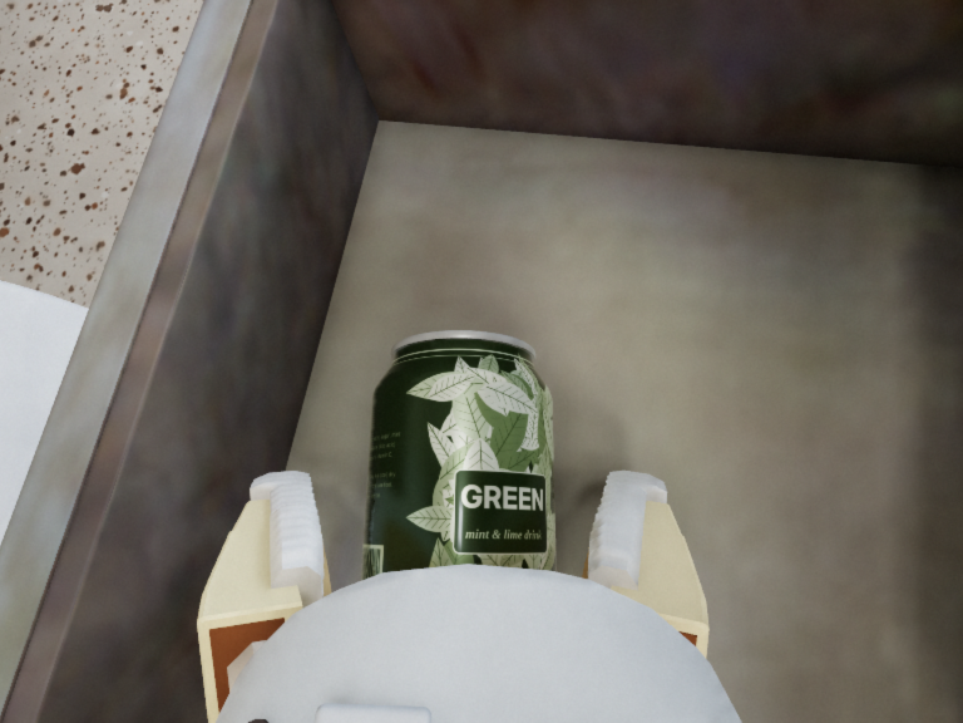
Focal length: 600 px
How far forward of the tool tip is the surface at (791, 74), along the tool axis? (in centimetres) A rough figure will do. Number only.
5
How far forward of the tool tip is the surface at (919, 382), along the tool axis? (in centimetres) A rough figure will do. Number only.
3
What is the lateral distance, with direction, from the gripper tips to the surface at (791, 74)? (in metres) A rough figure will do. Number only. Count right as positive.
0.13
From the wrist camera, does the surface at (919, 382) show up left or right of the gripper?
right
